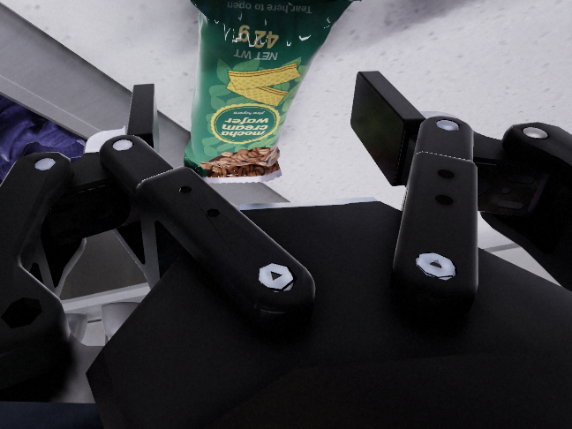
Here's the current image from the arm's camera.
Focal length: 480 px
The range from the camera to the green snack bar at pixel (234, 93) is 0.171 metres.
The distance from the camera to point (457, 22) comes out to 0.194 metres.
Point (408, 337) appears at a camera distance of 0.081 metres.
